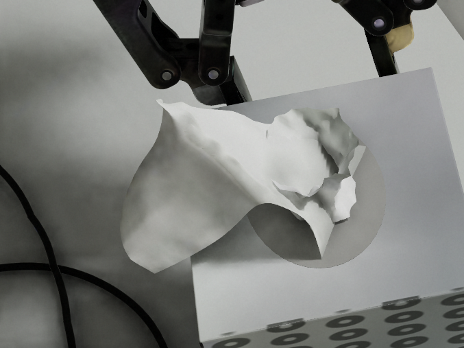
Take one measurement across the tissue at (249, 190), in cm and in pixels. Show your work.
Physical size ≈ 8.7 cm
Opposite edges: (129, 184), (355, 196)
Size in pixels = √((355 - 129)² + (196 - 184)²) = 226 px
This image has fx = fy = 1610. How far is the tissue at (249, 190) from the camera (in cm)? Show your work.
Distance from the camera = focal length × physical size / size in pixels = 1610 × 8.7 / 226 = 62.0 cm
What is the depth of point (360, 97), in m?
0.659
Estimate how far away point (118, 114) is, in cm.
85.4
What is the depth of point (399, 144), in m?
0.638
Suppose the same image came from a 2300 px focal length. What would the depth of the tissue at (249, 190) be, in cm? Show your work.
Distance from the camera = focal length × physical size / size in pixels = 2300 × 8.7 / 226 = 88.5 cm
